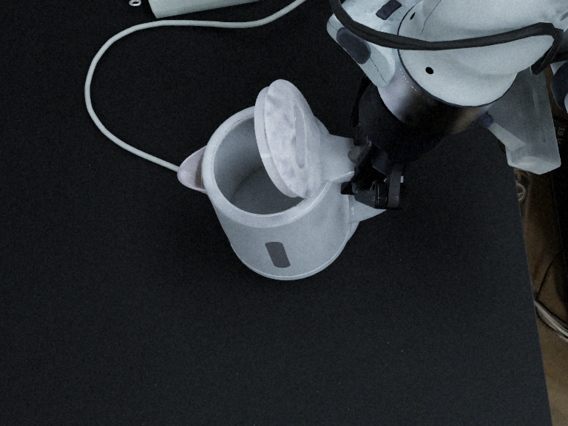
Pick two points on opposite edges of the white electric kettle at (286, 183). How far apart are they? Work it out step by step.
Physical size ≈ 14.7 cm
Opposite edges: (228, 240), (336, 135)
Size in pixels = sqrt((336 - 228)^2 + (240 - 135)^2) = 151 px
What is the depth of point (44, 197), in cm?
106.8
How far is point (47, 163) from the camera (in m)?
1.084
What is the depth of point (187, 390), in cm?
94.5
